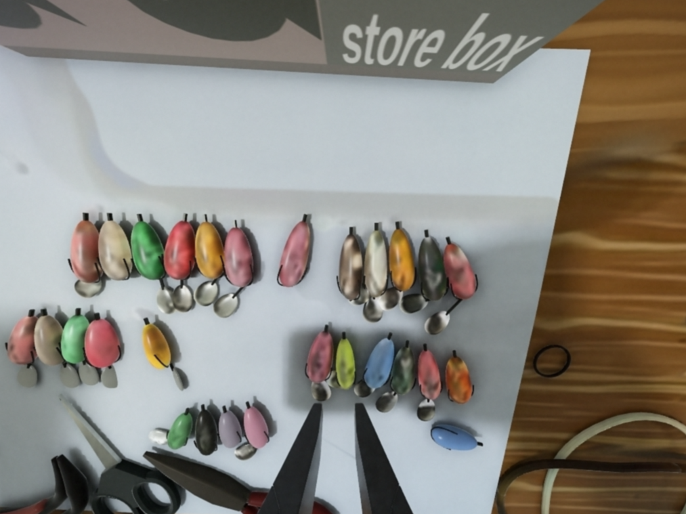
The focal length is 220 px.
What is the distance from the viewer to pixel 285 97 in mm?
116

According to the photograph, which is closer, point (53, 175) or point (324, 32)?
point (324, 32)

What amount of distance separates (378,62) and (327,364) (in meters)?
0.16

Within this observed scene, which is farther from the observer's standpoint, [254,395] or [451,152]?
[254,395]

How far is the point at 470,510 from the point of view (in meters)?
0.17

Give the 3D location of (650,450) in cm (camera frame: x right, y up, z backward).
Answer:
(22.8, -14.4, -16.4)

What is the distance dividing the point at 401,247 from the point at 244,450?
0.588ft

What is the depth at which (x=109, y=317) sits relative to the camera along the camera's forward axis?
14.1 cm

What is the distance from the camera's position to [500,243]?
13.1 centimetres

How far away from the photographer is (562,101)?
11.6 centimetres

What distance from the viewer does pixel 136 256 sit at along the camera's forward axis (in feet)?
0.40

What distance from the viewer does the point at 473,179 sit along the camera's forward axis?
0.407 feet

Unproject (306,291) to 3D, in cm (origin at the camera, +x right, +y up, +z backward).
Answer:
(-2.3, -2.1, -13.8)

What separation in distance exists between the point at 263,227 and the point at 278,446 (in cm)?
15.8

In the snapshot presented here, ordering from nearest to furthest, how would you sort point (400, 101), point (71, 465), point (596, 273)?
1. point (400, 101)
2. point (596, 273)
3. point (71, 465)

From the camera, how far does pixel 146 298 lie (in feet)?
0.46

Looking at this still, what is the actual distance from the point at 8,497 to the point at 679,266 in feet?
1.64
